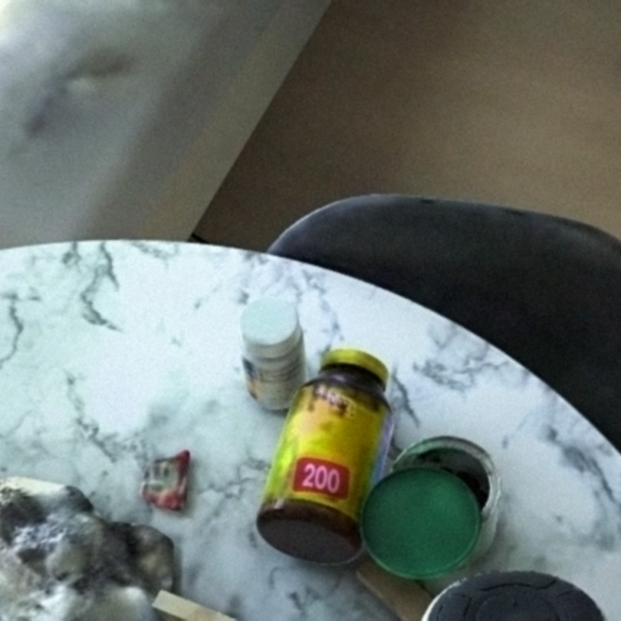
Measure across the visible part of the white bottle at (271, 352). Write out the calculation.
True size ≈ 5.0 cm
Endpoints: (241, 358), (304, 347)
Size in the image = √((304 − 241)² + (358 − 347)²) = 64 px
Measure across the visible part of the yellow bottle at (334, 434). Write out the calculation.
True size ≈ 15.5 cm
Endpoints: (302, 560), (353, 365)
Size in the image = √((353 − 302)² + (560 − 365)²) = 202 px
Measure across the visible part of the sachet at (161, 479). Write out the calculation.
True size ≈ 3.6 cm
Endpoints: (141, 478), (186, 481)
Size in the image = √((186 − 141)² + (481 − 478)²) = 45 px
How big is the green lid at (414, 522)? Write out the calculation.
True size ≈ 8.9 cm
Endpoints: (359, 522), (481, 522)
Size in the image = 481 − 359 = 122 px
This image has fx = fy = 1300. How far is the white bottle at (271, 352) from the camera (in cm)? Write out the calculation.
Distance = focal length × true size / size in the image = 1300 × 5.0 / 64 = 101.6 cm
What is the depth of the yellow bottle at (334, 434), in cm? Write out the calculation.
Distance = focal length × true size / size in the image = 1300 × 15.5 / 202 = 99.8 cm
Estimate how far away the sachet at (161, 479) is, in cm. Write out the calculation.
Distance = focal length × true size / size in the image = 1300 × 3.6 / 45 = 104.0 cm
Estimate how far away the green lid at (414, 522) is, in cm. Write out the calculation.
Distance = focal length × true size / size in the image = 1300 × 8.9 / 122 = 94.8 cm
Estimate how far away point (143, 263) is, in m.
1.159
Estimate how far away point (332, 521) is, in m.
0.936
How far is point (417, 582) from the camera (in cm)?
98.9
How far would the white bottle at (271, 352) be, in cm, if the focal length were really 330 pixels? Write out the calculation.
Distance = focal length × true size / size in the image = 330 × 5.0 / 64 = 25.8 cm
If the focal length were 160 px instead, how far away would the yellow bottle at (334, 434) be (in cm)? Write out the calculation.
Distance = focal length × true size / size in the image = 160 × 15.5 / 202 = 12.3 cm
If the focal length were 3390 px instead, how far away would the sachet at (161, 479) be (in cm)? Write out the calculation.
Distance = focal length × true size / size in the image = 3390 × 3.6 / 45 = 271.2 cm
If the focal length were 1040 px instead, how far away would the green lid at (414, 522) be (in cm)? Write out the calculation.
Distance = focal length × true size / size in the image = 1040 × 8.9 / 122 = 75.9 cm
